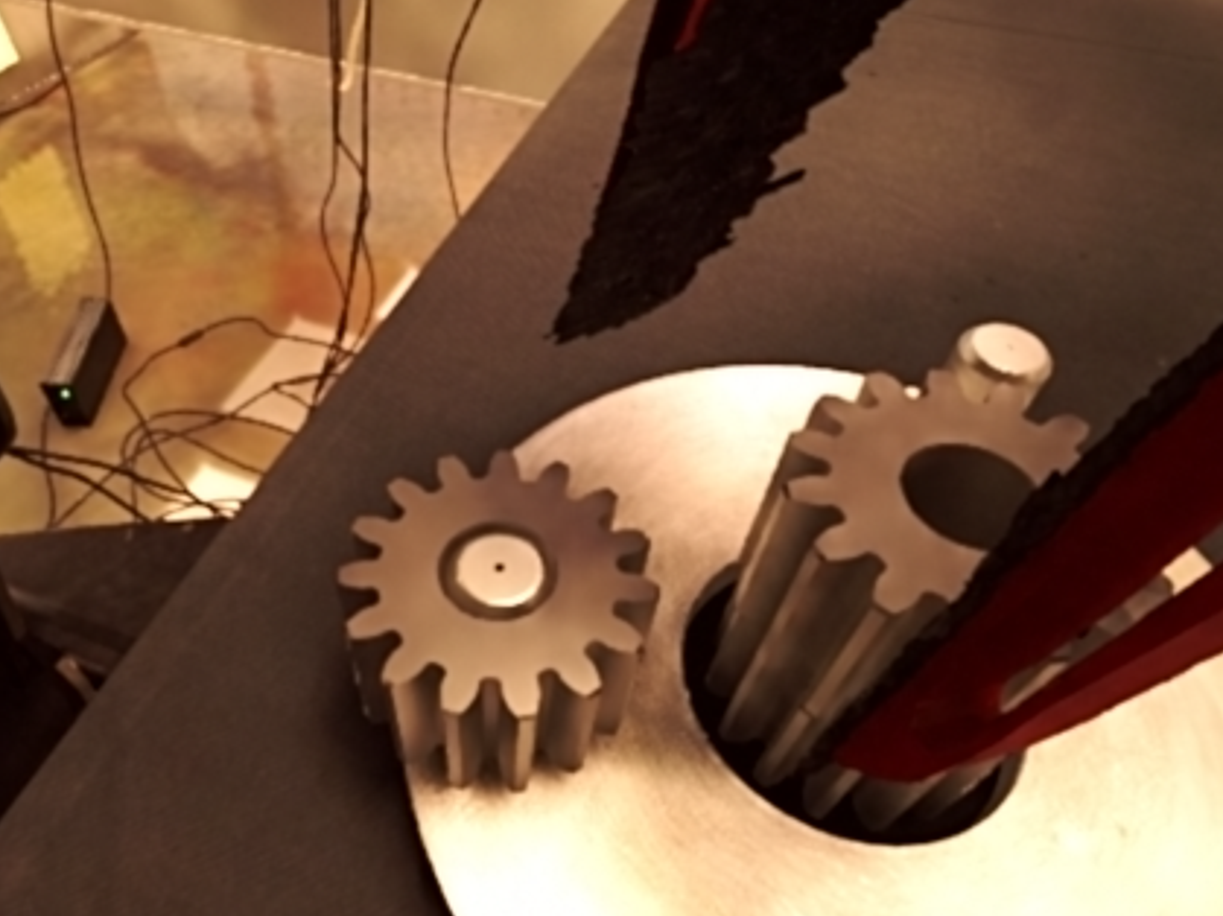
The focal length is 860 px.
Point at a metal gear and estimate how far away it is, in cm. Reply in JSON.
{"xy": [465, 698], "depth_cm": 10.2}
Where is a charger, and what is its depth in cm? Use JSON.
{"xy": [89, 345], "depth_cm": 138.5}
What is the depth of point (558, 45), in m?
1.163
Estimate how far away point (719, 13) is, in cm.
8.4
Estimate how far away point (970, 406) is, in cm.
10.6
